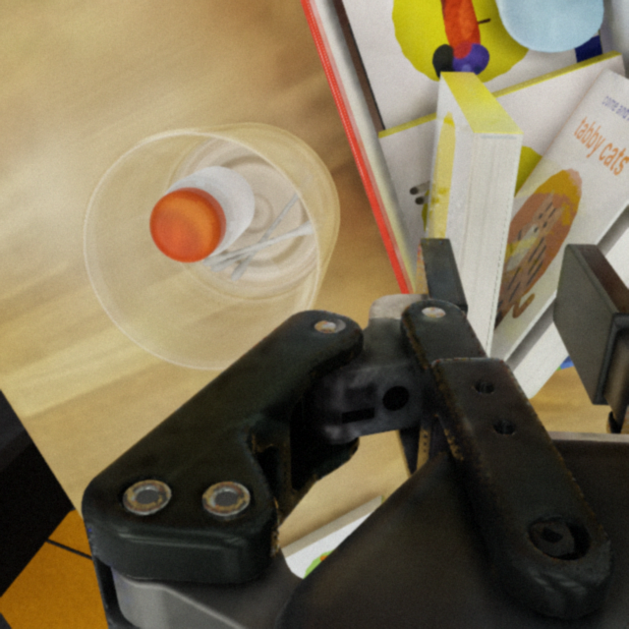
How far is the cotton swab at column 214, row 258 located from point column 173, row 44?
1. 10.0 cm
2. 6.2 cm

1

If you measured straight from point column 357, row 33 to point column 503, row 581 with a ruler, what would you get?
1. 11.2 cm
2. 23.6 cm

2

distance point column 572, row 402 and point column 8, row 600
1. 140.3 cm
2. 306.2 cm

1

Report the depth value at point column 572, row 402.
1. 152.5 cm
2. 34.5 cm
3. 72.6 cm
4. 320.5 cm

2

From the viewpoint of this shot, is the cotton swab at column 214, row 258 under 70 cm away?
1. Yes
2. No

1

